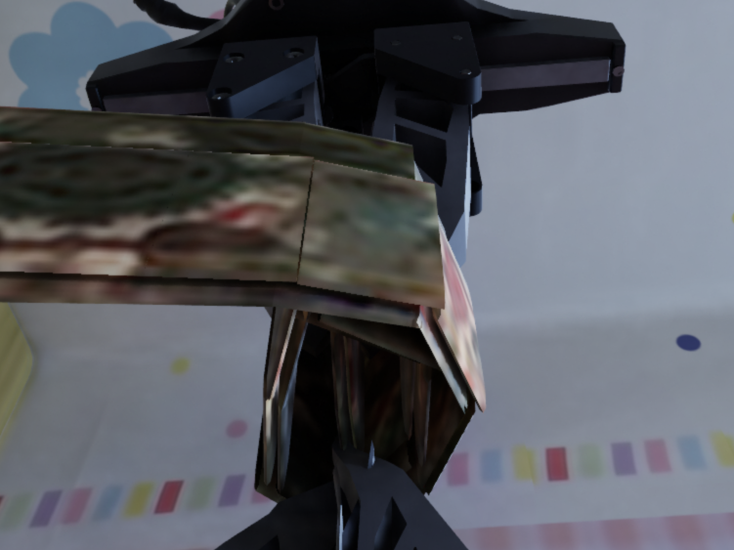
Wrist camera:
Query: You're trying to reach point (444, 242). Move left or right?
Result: Right.
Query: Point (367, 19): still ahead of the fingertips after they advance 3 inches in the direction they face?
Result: Yes.
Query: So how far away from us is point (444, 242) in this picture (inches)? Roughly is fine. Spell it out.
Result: Five inches.
